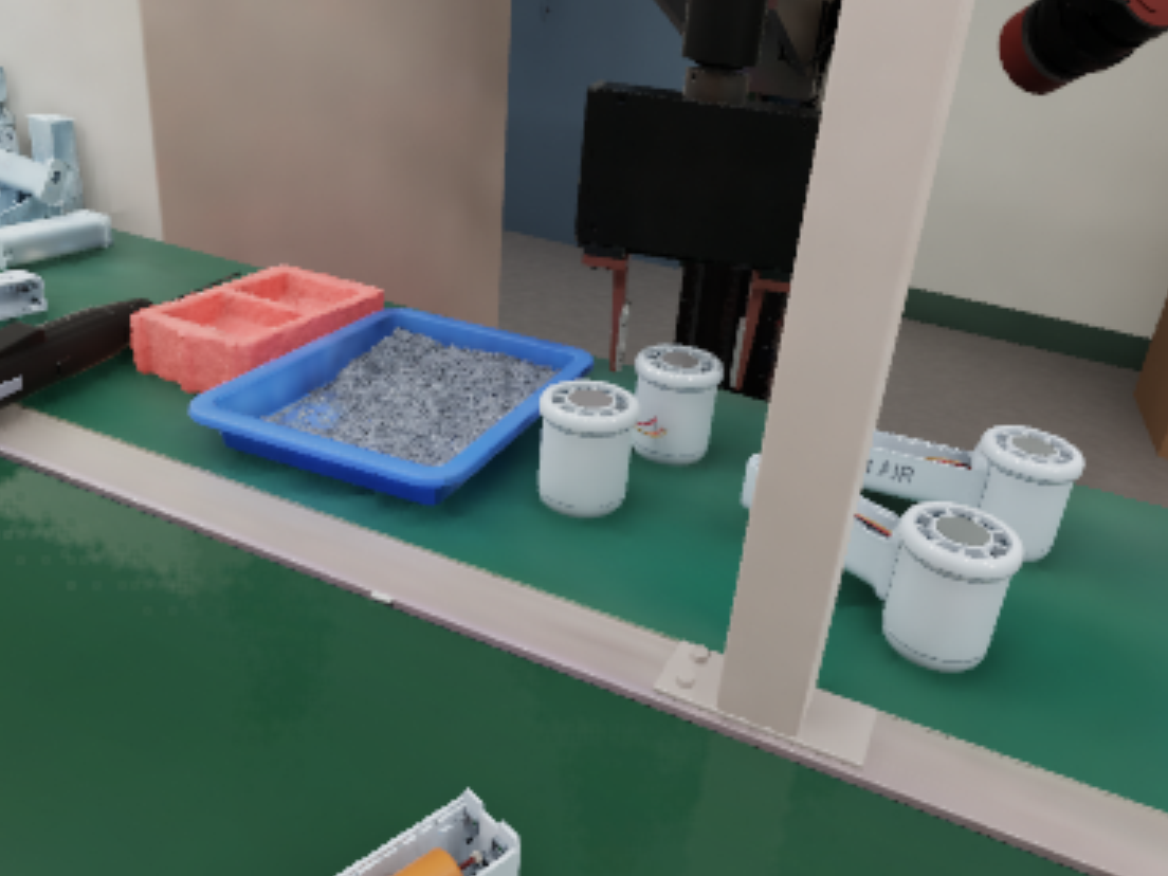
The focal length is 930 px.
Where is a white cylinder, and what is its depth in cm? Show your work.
Location: (661, 372)
Opposite edges: (674, 465), (680, 346)
Size in the image = sqrt((680 - 674)**2 + (465 - 346)**2) = 119 px
Physical size ~ 7.7 cm
Distance from the camera = focal length * physical size / size in the image = 930 * 7.7 / 119 = 60.2 cm
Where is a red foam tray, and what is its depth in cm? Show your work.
Location: (172, 341)
Opposite edges: (136, 363), (374, 285)
Size in the image = sqrt((374 - 136)**2 + (363 - 285)**2) = 250 px
Physical size ~ 17.1 cm
Distance from the camera = focal length * physical size / size in the image = 930 * 17.1 / 250 = 63.6 cm
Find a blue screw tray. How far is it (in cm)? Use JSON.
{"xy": [242, 398], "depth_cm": 56.4}
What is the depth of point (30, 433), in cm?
53.8
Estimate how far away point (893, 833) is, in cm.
35.0
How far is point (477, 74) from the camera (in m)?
1.320
